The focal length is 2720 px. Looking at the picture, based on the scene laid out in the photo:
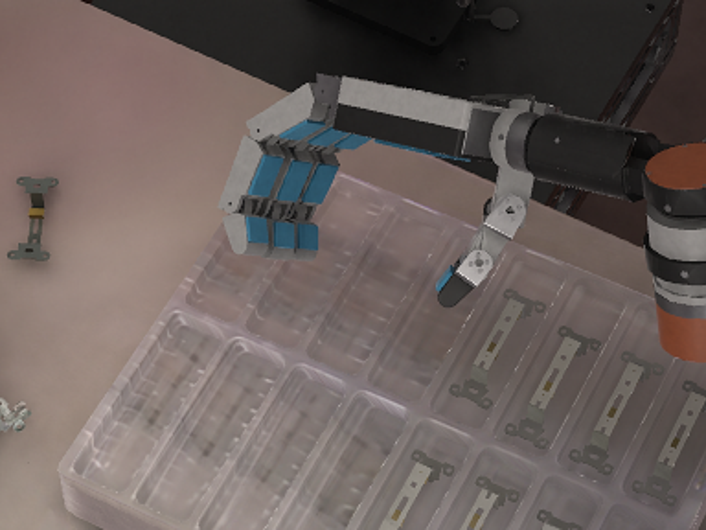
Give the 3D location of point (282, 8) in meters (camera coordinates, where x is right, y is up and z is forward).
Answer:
(-0.072, 0.261, 2.767)

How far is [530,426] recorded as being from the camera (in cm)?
200.8

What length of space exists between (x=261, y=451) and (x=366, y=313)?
0.465 ft

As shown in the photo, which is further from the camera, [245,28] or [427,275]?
[245,28]

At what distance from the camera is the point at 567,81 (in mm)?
2717

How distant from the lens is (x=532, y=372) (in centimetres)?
203.4

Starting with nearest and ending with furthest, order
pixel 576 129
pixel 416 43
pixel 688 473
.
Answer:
pixel 576 129
pixel 688 473
pixel 416 43

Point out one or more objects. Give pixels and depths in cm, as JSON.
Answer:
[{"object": "metal bracket", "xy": [30, 251], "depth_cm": 214.5}]

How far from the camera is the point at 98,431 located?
6.559 feet

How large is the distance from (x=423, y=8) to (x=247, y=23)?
179mm

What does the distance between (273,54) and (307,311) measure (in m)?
0.72

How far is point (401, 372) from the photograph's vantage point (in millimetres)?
2034

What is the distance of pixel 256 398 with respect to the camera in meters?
2.02

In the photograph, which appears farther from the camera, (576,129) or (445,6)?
(445,6)

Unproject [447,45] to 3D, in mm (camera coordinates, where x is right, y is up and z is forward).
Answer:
(95, 221, 2742)

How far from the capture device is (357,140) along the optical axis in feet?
6.49

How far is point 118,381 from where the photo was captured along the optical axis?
2018 millimetres

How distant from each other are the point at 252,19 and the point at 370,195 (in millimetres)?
684
